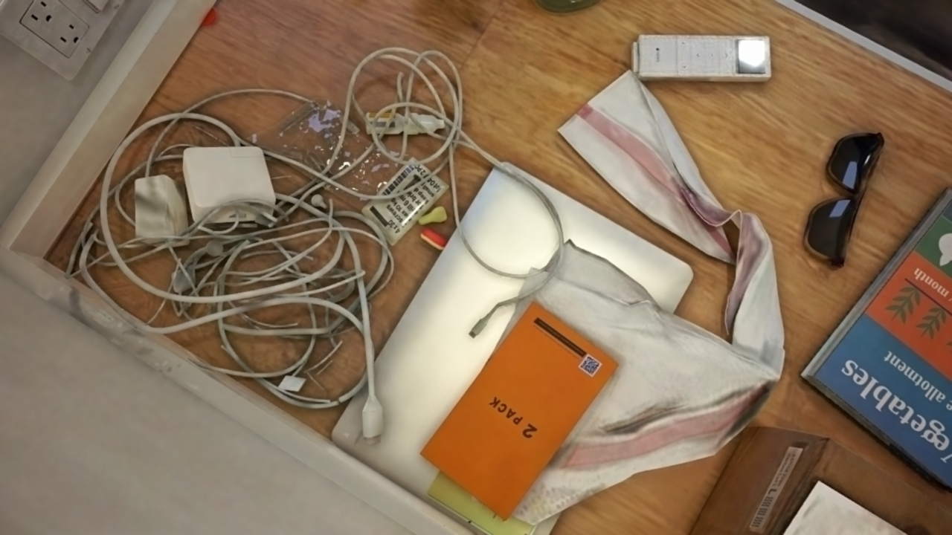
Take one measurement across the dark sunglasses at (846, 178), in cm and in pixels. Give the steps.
True span: about 13.2 cm
Edge pixels: (820, 258), (861, 133)
Span in the image = sqrt((861 - 820)^2 + (258 - 133)^2) = 132 px
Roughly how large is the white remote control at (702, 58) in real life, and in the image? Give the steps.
True span: about 13.6 cm
Edge pixels: (631, 57), (770, 59)
Span in the image = sqrt((770 - 631)^2 + (59 - 57)^2) = 139 px
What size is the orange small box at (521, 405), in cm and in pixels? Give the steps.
True span: about 17.0 cm
Edge pixels: (462, 487), (576, 332)
Span in the image = sqrt((576 - 462)^2 + (487 - 332)^2) = 192 px
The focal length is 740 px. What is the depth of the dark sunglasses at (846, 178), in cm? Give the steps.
Depth = focal length * true span / span in the image = 740 * 13.2 / 132 = 74.0 cm
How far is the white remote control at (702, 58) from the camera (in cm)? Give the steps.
Depth = focal length * true span / span in the image = 740 * 13.6 / 139 = 72.4 cm
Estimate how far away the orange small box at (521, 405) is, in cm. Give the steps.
Depth = focal length * true span / span in the image = 740 * 17.0 / 192 = 65.5 cm
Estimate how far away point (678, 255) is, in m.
0.714
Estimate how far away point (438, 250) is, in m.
0.719
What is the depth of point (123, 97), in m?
0.708
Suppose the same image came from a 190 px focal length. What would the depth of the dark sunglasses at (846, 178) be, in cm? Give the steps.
Depth = focal length * true span / span in the image = 190 * 13.2 / 132 = 19.0 cm
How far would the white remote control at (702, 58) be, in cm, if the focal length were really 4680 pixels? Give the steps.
Depth = focal length * true span / span in the image = 4680 * 13.6 / 139 = 457.9 cm
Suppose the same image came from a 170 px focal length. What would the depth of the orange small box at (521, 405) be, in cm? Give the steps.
Depth = focal length * true span / span in the image = 170 * 17.0 / 192 = 15.1 cm
